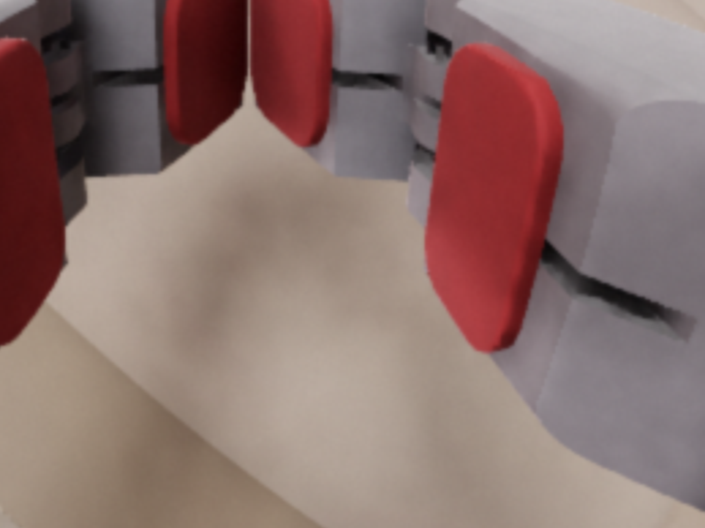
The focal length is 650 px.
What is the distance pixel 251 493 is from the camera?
0.181m

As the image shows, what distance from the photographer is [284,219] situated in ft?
0.635

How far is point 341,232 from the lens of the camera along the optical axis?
19.6 centimetres

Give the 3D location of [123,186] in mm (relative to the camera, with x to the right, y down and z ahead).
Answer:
(-68, -22, 186)

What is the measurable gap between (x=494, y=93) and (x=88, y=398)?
0.496 ft

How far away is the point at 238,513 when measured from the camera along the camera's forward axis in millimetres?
176

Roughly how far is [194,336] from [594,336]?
0.146 m

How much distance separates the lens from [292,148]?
7.73 inches

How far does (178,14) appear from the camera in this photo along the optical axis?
9.2 centimetres

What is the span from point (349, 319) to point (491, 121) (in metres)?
0.136

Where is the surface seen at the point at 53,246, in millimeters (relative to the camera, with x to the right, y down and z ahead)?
(-35, -1, 71)

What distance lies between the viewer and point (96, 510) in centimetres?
15.7

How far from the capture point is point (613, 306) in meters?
0.056

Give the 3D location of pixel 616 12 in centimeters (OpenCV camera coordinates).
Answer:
(3.2, -2.8, 6.9)

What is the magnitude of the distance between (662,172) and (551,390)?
0.025 metres

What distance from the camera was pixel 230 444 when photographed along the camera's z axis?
0.184 meters

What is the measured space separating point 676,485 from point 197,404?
0.148m
